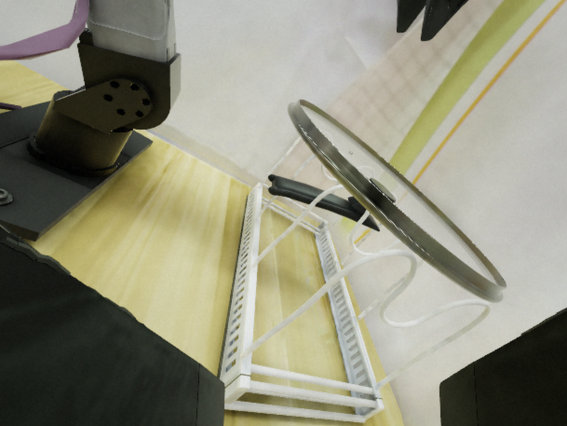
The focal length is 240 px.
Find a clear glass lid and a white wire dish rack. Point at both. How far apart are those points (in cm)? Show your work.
Clear glass lid: at (422, 214), depth ≈ 34.5 cm
White wire dish rack: at (339, 295), depth ≈ 38.4 cm
Offset across the image ≈ 17.9 cm
Depth offset = 38.4 − 34.5 = 3.9 cm
Total distance = √(offset across the image² + depth offset²) = √(17.9² + 3.9²) = 18.3 cm
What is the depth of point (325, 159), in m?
0.170
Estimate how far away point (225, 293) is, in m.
0.271
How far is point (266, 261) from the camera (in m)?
0.357
